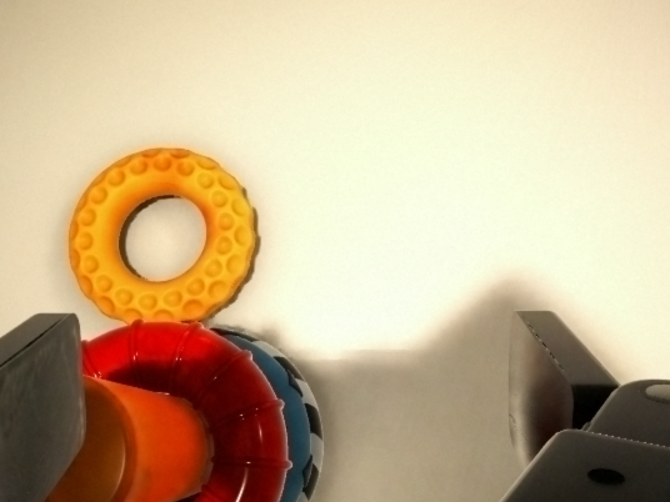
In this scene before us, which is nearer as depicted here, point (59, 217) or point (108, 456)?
point (108, 456)

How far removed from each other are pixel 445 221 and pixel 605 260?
7.9cm

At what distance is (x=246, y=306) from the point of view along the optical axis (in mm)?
392

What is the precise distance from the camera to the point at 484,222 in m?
0.397

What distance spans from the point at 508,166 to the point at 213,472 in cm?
21.6

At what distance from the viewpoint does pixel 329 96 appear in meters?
0.415

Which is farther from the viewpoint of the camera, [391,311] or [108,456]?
[391,311]

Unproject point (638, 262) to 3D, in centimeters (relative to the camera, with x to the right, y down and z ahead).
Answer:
(14.6, 0.6, 38.9)

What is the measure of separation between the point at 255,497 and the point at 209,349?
0.052m

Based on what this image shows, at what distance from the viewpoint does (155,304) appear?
36.6 cm

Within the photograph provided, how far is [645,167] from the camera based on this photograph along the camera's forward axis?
399 mm

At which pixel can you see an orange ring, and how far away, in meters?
[125, 290], 0.369 meters

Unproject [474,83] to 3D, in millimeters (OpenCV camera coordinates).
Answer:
(71, -86, 413)

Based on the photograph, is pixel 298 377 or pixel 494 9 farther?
pixel 494 9

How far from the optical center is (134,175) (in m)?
0.381

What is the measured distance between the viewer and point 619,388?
0.084 meters

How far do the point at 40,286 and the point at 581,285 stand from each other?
0.262 meters

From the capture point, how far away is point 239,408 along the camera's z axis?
0.271 meters
